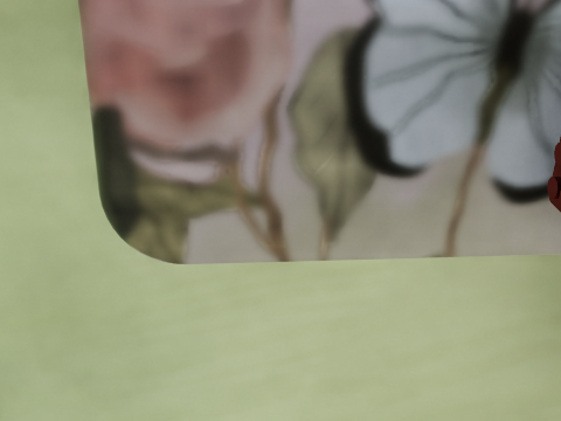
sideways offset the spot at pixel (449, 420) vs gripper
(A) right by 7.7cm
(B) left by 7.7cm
(A)
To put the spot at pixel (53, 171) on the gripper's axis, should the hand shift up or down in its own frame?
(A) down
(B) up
(A)
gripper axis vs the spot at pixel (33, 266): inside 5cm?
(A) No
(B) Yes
(A)
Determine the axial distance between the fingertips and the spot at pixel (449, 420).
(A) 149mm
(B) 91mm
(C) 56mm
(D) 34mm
(B)
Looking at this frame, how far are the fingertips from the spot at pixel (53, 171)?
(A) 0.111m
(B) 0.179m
(A)
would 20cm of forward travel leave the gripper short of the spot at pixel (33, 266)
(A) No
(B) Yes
(A)
